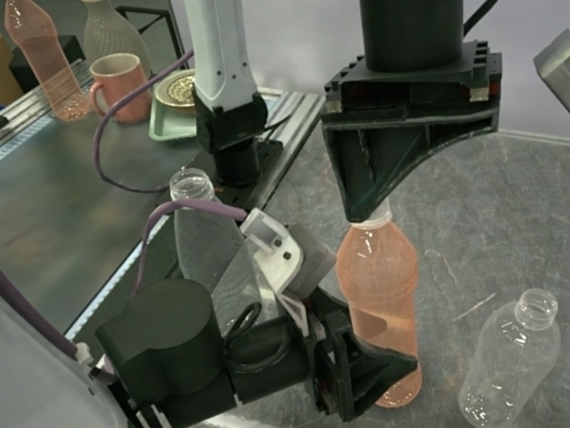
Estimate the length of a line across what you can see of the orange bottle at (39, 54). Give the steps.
Physical span ≈ 5.7 cm
Opposite edges: (28, 61), (59, 43)
Apparent span = √((59 - 28)² + (61 - 43)²) = 36 px
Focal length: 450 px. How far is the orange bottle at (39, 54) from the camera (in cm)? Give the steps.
Depth = focal length × physical span / apparent span = 450 × 5.7 / 36 = 71.2 cm
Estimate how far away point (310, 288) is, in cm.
31.3
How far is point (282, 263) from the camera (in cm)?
30.8
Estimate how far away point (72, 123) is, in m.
0.83
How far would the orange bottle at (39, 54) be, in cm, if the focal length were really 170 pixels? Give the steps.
Depth = focal length × physical span / apparent span = 170 × 5.7 / 36 = 26.9 cm
